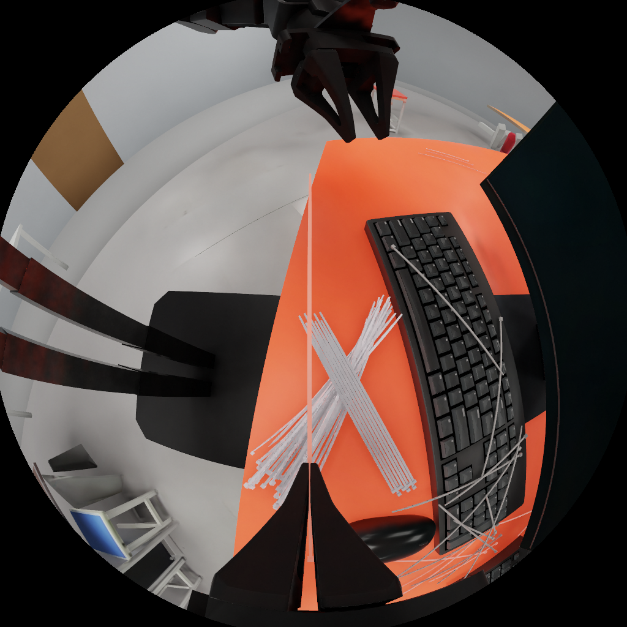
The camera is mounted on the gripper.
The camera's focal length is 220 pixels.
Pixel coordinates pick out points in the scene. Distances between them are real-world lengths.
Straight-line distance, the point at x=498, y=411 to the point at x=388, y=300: 7.0 inches.
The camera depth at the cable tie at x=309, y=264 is 4.7 inches.
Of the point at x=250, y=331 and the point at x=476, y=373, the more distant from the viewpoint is the point at x=250, y=331.
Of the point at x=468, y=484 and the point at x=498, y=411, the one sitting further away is the point at x=498, y=411.
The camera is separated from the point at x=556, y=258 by 4.8 inches.
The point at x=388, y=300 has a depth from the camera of 8.3 inches.
